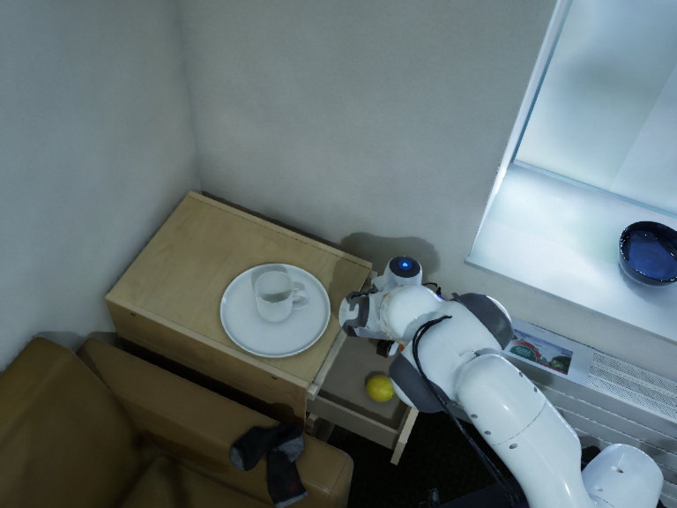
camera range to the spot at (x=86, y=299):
1.7 m
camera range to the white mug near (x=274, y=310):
1.6 m
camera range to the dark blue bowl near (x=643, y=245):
1.8 m
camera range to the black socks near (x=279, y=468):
1.5 m
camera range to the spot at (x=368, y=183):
1.7 m
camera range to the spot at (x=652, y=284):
1.7 m
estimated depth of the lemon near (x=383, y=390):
1.7 m
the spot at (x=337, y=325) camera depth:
1.7 m
